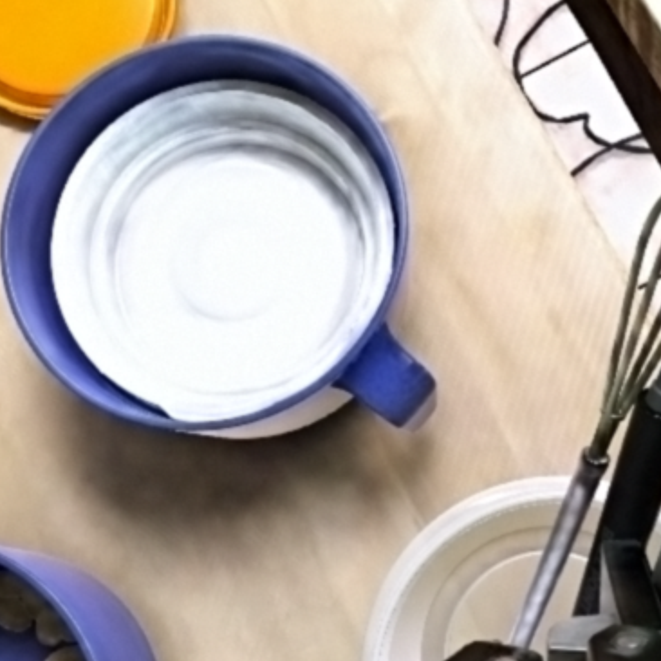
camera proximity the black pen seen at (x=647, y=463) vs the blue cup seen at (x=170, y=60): the black pen
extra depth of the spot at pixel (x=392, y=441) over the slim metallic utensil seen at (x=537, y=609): 6.9 centimeters
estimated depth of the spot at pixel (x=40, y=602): 26.2 centimeters
